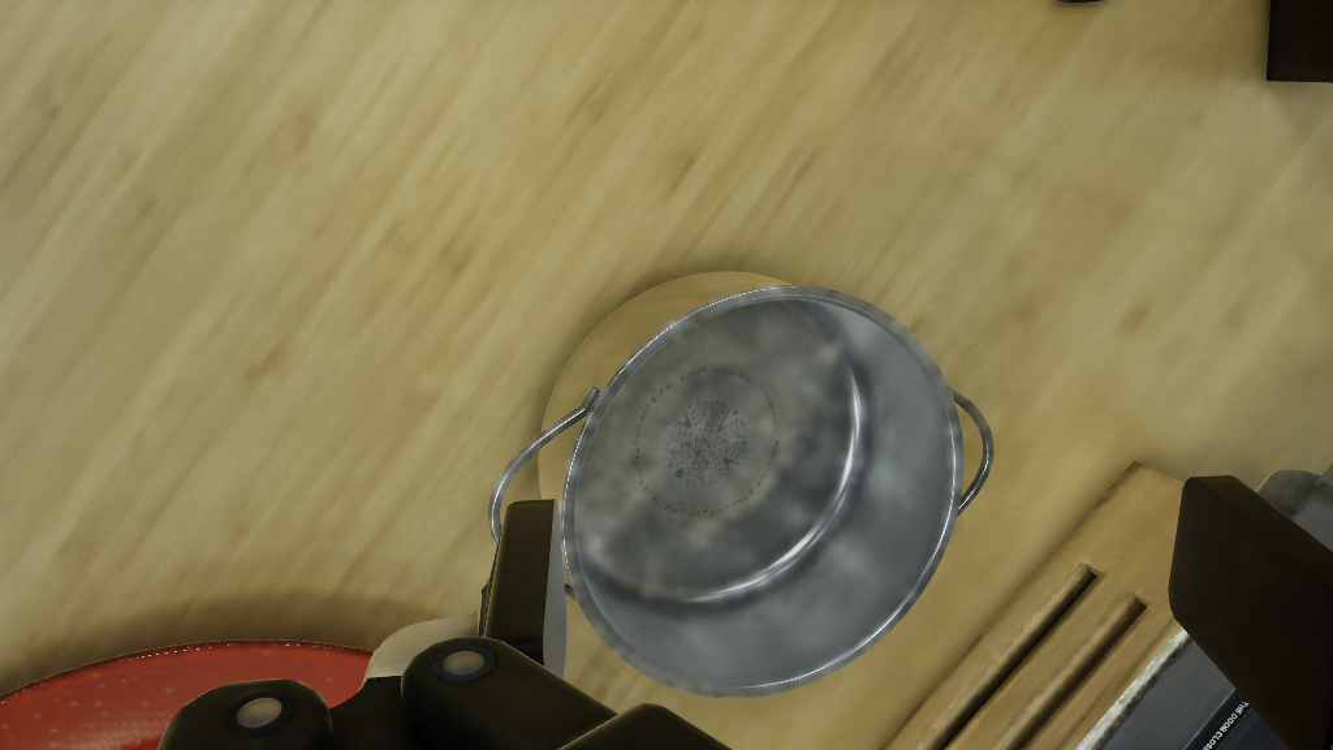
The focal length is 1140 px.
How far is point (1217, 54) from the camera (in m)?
0.393
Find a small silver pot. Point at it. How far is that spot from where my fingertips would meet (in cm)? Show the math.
Where the fingertips would meet: at (850, 503), depth ≈ 17.1 cm
Small silver pot: at (711, 409), depth ≈ 36.3 cm
Forward = object depth − fingertip depth = 36.3 − 17.1 = 19.2 cm
Right of the fingertips ≈ -1.3 cm
Down from the fingertips ≈ -0.8 cm
Straight-line distance = √(forward² + right² + down²) = √(19.2² + (-1.3)² + (-0.8)²) = 19.3 cm
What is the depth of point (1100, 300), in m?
0.403
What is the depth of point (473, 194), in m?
0.324
